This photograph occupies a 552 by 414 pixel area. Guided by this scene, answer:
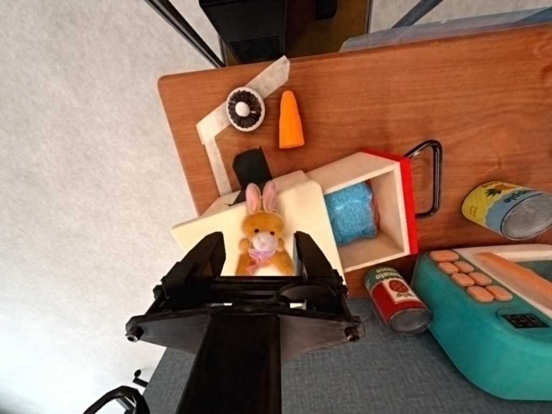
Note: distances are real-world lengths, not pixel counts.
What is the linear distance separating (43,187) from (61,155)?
0.27 metres

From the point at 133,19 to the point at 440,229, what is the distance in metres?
1.20

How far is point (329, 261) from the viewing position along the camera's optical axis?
18.4 centimetres

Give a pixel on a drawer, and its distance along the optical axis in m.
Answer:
[359,166], 0.187 m

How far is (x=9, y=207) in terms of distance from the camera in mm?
1033

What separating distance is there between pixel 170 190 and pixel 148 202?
0.541 ft

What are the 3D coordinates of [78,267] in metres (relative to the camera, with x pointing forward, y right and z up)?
(1.218, -1.395, -0.428)

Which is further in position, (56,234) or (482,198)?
(56,234)

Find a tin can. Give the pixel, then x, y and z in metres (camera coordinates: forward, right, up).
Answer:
(503, 199), at (0.217, 0.287, 0.010)

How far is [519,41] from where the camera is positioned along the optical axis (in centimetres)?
18.5

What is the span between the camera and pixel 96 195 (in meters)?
0.99

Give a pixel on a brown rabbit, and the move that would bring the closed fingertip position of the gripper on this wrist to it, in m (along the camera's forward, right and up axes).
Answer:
[259, 235], offset (0.000, 0.000, 0.006)

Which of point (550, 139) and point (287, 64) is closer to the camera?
point (287, 64)

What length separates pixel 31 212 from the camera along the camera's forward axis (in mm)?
1044

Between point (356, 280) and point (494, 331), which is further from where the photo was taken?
point (356, 280)

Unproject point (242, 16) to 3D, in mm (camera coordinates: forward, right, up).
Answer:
(352, -68, 388)

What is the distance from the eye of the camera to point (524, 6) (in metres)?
0.63

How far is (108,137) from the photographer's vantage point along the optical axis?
2.812ft

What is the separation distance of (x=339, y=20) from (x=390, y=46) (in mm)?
538

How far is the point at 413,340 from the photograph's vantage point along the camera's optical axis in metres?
0.28
